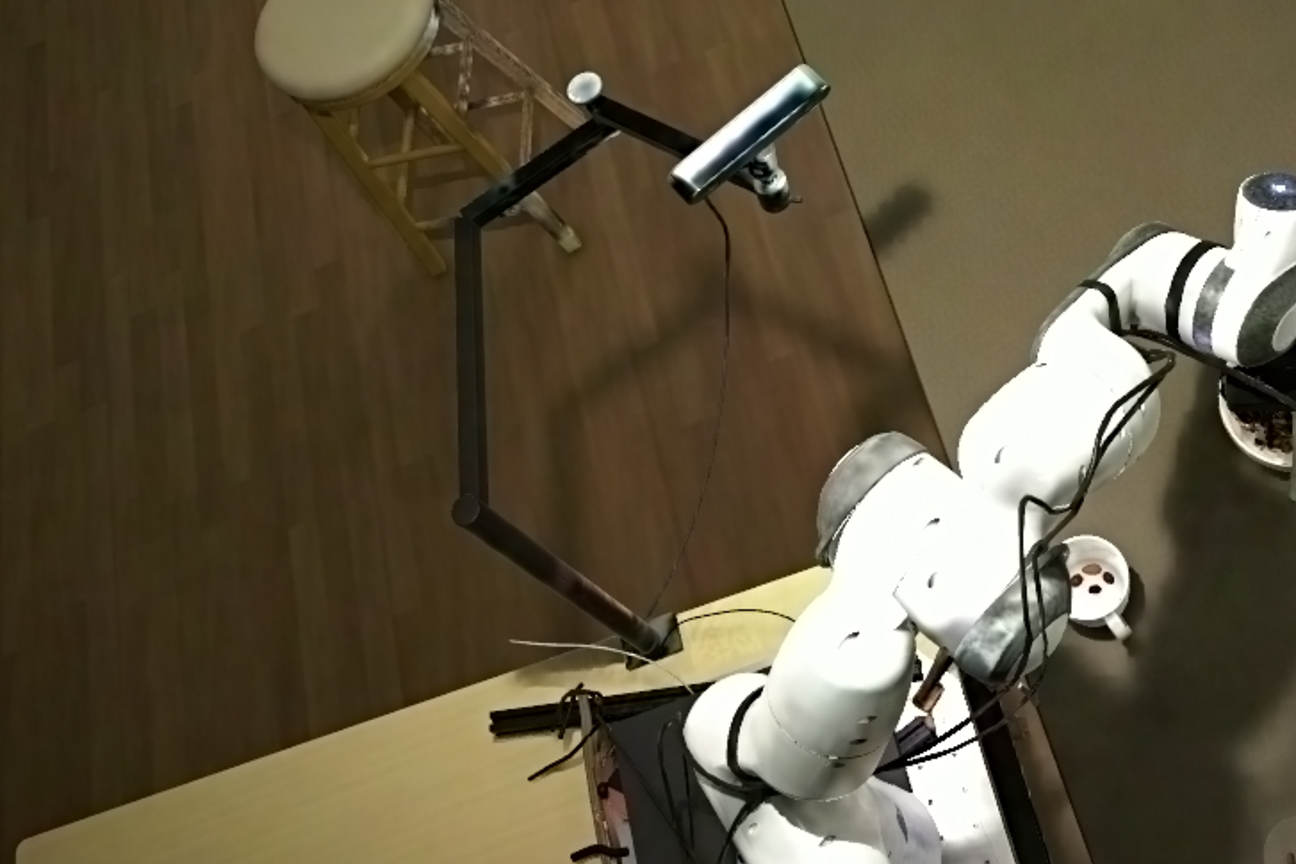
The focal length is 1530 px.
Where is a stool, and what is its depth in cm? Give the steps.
Position in the image: (373, 43)
Edge pixels: (338, 151), (465, 16)
Apparent size = √((465 − 338)² + (151 − 16)²) = 185 px
Actual size ≈ 34.8 cm
Distance from the camera = focal length × actual size ÷ apparent size = 1530 × 34.8 ÷ 185 = 287.8 cm
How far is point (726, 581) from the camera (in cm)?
277.4
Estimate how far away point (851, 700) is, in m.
1.141
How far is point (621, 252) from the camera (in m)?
3.164
